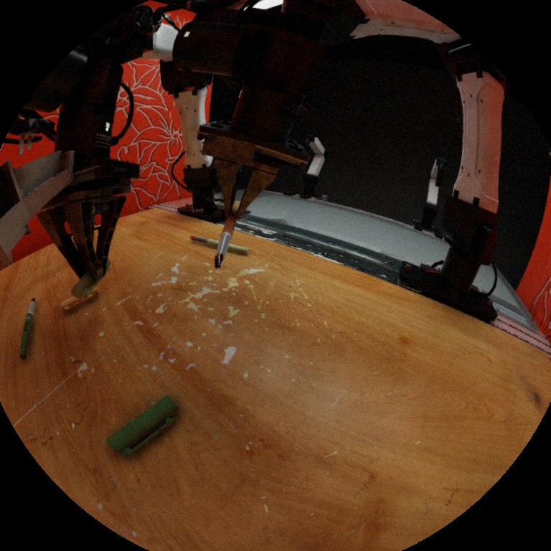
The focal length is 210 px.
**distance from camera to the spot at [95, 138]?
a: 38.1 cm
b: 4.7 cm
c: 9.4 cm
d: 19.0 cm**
c: 9.4 cm

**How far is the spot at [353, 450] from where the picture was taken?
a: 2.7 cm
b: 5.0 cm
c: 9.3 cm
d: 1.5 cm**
c: 9.3 cm

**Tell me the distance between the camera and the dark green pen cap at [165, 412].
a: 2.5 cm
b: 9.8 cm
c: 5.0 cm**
b: 9.8 cm

